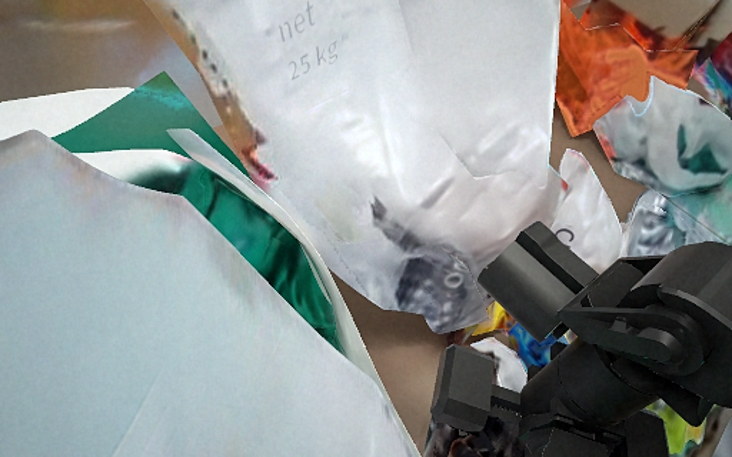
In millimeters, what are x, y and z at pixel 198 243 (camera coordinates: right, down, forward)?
(-110, 10, 309)

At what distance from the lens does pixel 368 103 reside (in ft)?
1.480

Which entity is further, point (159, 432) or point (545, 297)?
point (545, 297)

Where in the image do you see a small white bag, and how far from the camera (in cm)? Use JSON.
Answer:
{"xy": [691, 144], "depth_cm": 93.4}

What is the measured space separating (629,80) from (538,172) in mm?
631

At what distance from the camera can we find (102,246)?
0.940 feet

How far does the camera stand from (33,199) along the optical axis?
11.79 inches

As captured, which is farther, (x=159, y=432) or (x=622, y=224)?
(x=622, y=224)

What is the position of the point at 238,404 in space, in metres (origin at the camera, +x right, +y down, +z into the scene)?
(-0.069, 0.095, 0.255)

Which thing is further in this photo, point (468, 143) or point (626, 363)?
point (468, 143)

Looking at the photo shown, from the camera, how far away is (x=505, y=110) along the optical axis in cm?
46.1

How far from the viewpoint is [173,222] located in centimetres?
31.2

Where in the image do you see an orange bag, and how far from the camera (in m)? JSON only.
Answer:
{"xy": [601, 83], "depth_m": 0.943}

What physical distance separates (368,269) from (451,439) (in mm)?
216

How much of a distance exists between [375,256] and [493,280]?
0.503ft

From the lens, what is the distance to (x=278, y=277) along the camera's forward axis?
44.5cm

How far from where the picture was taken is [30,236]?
0.929 ft

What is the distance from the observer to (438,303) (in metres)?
0.512

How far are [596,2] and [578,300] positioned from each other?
3.332 ft
